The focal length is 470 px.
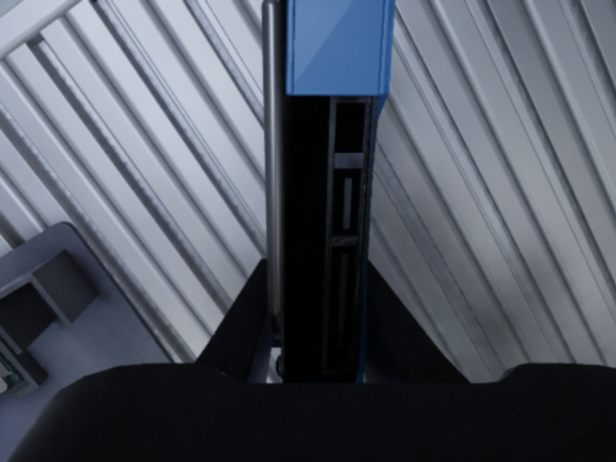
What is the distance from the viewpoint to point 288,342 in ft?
0.369

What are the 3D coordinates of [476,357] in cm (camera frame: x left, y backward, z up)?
(-10.5, -29.7, -7.9)

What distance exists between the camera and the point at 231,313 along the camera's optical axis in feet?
0.380

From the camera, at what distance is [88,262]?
264 mm

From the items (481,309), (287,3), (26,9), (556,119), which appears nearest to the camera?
(287,3)

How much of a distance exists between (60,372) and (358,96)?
0.273 metres

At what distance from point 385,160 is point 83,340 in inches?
8.19

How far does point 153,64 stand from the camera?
0.791ft

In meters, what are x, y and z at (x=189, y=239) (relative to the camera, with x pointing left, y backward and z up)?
(0.068, -0.268, -0.005)

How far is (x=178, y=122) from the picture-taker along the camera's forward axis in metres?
0.261

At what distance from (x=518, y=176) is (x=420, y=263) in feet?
0.235

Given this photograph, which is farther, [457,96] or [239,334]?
[457,96]

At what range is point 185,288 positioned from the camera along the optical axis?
277 mm

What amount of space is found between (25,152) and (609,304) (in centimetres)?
36.3

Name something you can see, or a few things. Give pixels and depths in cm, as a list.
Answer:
- hard disk (322,175): 10.1 cm

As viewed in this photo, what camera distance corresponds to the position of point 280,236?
0.340 feet

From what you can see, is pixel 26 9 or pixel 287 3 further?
pixel 26 9

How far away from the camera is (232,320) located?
11.4cm
